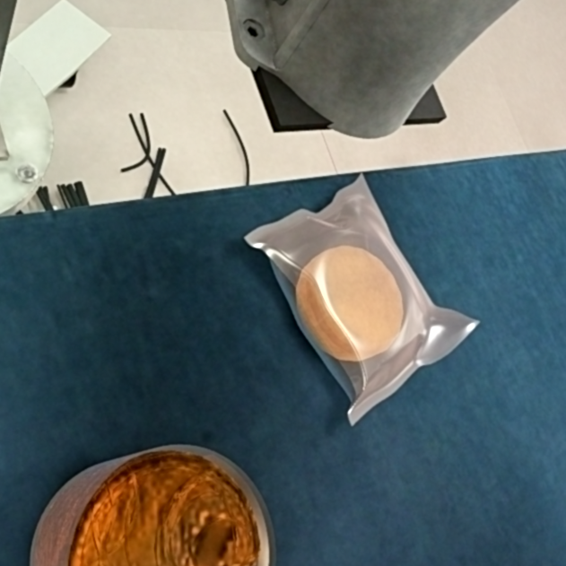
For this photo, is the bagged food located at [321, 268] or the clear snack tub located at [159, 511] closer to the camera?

the clear snack tub

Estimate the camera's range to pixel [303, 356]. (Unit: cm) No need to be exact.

37 cm

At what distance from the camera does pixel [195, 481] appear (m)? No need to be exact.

0.24 m

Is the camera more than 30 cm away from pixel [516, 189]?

yes

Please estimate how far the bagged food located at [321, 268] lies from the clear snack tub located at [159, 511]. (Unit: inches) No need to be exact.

7 in

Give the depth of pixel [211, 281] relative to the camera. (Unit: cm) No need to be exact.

35 cm

